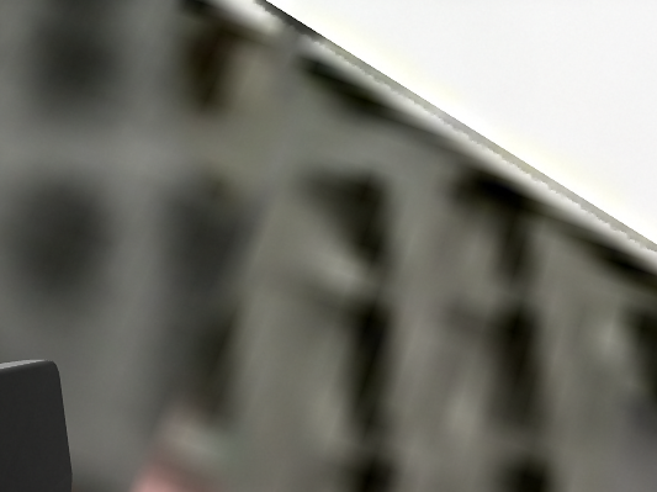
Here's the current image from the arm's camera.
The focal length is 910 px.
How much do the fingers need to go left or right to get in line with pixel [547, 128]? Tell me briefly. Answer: Maybe 3.2 cm right.
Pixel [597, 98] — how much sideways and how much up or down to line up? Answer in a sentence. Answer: Go 4.4 cm right and 1.0 cm up.
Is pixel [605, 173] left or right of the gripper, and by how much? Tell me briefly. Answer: Probably 4.5 cm right.
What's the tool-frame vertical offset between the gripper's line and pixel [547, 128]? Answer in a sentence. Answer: Go 0.4 cm up.
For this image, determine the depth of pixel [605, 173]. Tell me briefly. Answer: 20.5 cm from the camera.
